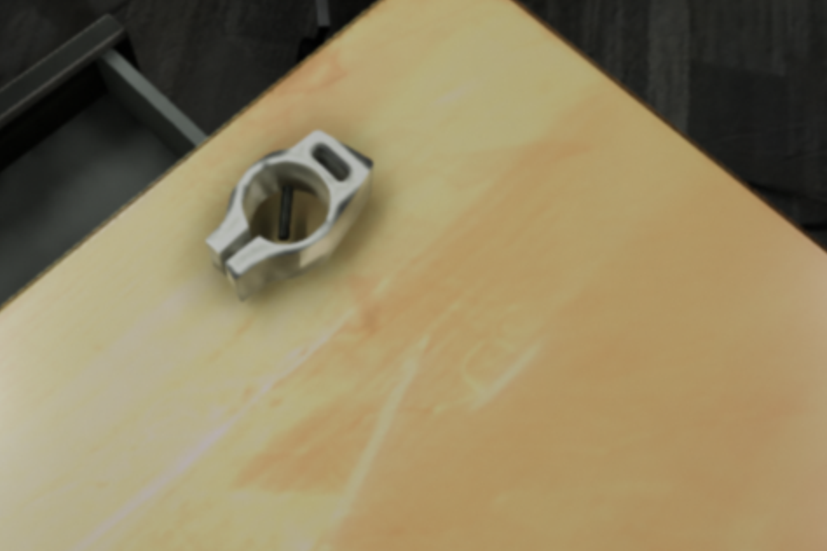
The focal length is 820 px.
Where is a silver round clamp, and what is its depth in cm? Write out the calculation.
Position in the image: (292, 171)
Edges: (233, 291), (338, 140)
Span in the image = √((338 - 233)² + (291 - 140)²) = 184 px
Actual span ≈ 5.5 cm
Depth = focal length · actual span / span in the image = 820 · 5.5 / 184 = 24.5 cm
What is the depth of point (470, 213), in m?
0.26
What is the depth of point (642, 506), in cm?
23.1
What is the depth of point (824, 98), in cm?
135.9
